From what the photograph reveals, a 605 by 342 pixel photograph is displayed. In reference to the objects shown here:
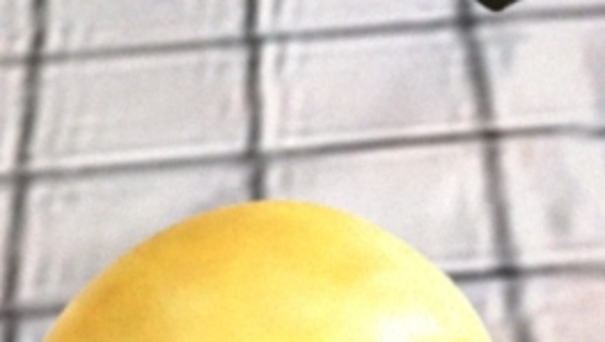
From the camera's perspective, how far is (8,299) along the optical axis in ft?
1.076

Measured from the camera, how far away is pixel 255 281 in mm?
228

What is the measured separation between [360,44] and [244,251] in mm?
149

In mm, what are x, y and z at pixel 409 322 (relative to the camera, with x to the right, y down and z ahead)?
(14, 20, 230)

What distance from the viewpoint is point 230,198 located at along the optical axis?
344 millimetres

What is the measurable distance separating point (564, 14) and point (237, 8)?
7.4 centimetres

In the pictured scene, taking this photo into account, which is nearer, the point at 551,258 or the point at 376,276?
the point at 376,276

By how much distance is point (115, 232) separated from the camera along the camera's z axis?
339mm

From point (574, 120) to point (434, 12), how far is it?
46mm

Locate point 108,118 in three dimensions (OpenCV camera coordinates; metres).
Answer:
(-0.041, -0.011, 0.364)

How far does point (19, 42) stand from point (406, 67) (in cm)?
8.8

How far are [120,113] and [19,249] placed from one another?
0.139 ft

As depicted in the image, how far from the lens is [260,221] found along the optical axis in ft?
0.787

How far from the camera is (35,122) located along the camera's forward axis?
36.4 centimetres

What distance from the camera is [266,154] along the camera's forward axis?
1.156ft

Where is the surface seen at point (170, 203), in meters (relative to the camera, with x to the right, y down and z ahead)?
(-0.027, 0.006, 0.344)

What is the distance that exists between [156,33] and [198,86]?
0.021 m

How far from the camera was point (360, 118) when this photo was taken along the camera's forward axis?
0.358 meters

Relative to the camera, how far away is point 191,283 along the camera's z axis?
0.753ft
